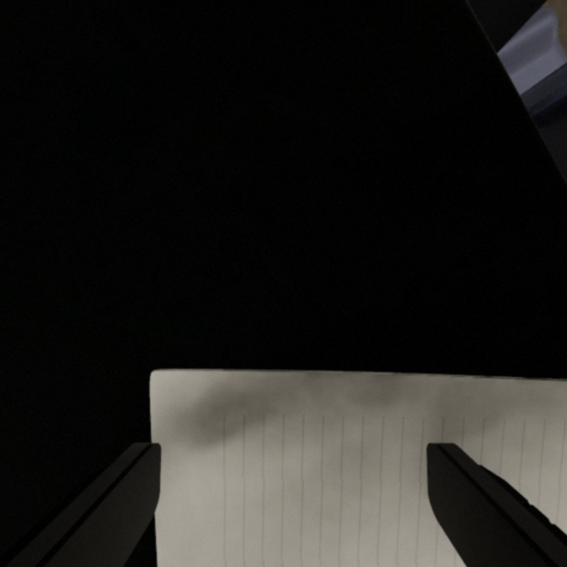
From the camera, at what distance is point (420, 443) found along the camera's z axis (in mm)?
83

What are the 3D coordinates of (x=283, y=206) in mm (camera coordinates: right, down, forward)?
(0, -31, 82)

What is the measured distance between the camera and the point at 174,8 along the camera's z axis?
79 millimetres

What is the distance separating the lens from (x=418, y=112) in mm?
77

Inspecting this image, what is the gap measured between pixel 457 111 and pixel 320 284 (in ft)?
0.28

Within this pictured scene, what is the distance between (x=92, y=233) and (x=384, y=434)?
14.2cm

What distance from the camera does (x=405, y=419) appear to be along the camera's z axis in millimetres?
82

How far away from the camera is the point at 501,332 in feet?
0.26

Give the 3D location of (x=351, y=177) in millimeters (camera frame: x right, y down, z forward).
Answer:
(27, -41, 80)

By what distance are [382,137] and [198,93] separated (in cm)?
7.3

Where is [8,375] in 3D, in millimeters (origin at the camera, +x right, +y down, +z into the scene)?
(-115, 39, 92)

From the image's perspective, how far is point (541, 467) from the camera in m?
0.08

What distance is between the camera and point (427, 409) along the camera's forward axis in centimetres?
8.1

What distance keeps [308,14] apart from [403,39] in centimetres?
3.7

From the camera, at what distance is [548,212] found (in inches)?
3.02

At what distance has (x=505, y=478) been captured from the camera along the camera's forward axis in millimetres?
82

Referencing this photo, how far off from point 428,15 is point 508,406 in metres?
0.15

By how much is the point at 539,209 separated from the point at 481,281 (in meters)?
0.04
